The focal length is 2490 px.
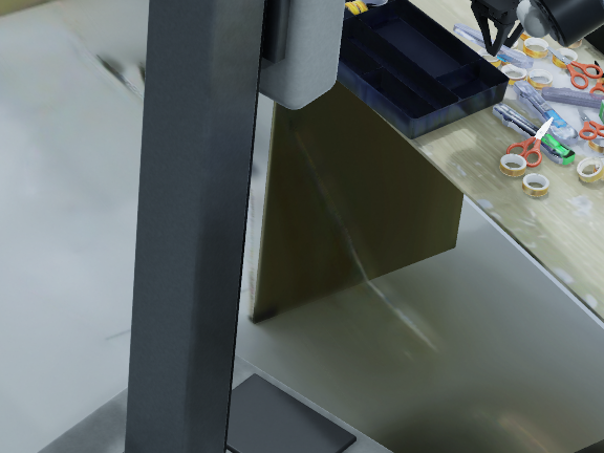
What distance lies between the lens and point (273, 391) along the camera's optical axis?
372.0 cm

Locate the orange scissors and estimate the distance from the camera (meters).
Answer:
[596,126], 3.412 meters

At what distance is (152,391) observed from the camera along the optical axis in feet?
10.89

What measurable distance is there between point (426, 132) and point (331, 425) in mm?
524

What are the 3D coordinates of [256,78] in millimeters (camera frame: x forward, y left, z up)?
(3040, 56, 181)

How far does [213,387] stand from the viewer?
333.1cm

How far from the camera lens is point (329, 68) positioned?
122.18 inches

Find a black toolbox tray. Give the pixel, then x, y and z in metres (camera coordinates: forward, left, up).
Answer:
(373, 58), at (3.514, -0.101, 0.237)

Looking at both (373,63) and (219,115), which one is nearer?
(219,115)

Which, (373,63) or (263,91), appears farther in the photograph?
(373,63)

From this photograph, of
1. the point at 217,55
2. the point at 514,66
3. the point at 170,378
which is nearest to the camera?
the point at 217,55

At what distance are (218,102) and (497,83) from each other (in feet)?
1.98

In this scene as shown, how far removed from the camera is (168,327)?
3.23m

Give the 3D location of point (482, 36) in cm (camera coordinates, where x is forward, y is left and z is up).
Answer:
(339.3, -24.6, 25.9)

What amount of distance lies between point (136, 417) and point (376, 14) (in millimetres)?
679

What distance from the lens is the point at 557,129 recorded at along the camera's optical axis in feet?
11.17

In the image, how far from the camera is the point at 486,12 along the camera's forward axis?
10.981 ft

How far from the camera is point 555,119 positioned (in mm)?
3419

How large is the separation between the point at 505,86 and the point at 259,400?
624 mm
